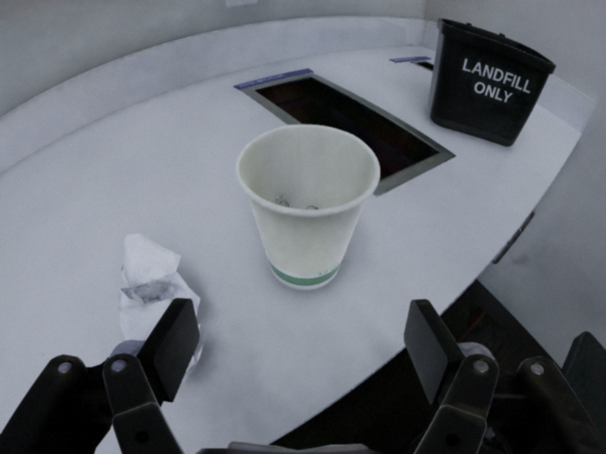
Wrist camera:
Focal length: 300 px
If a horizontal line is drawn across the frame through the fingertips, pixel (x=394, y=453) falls below it.
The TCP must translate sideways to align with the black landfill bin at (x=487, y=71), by 26cm to the right.
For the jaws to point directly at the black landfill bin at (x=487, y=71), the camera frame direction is up.
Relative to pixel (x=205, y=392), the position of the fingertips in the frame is higher.
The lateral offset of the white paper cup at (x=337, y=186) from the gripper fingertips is 3cm to the right.
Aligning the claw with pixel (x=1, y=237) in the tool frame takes 42cm to the left and 3cm down.
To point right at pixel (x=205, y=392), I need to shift 7cm to the left and 10cm down.
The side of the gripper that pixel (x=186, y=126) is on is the left.
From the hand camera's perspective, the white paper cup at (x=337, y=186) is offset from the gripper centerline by 3cm up.
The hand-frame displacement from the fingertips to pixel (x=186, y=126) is 18cm to the left, 8cm up and 33cm forward.
